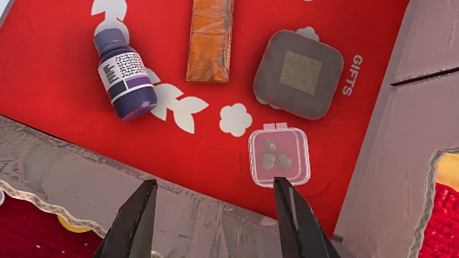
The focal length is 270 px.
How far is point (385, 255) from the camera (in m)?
0.142
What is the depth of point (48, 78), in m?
0.182
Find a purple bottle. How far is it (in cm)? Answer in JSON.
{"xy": [127, 104], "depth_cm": 15.5}
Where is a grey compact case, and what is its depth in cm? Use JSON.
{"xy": [302, 64], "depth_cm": 16.9}
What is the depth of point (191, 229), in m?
0.148
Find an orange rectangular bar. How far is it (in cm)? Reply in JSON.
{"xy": [208, 59], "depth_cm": 18.2}
